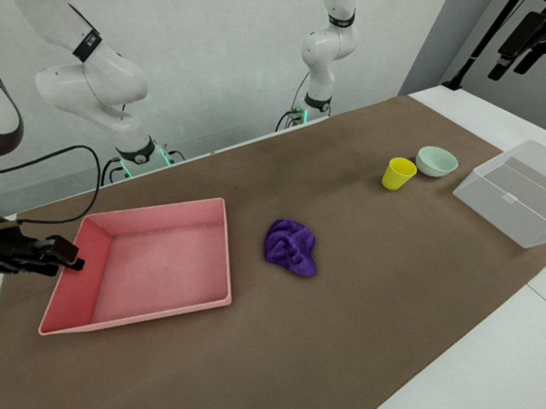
shallower of the spot at pixel (x=286, y=354) and the pink box near (x=114, y=250) - the spot at pixel (x=286, y=354)
farther one between the yellow cup near (x=392, y=180) and the light green bowl near (x=436, y=160) - the light green bowl
depth to the purple cloth near (x=293, y=236) - 49.8 cm
distance from camera to the spot at pixel (x=240, y=396) - 37.7 cm
distant one of the spot at pixel (x=320, y=86), the spot at pixel (x=429, y=298) - the spot at pixel (x=320, y=86)
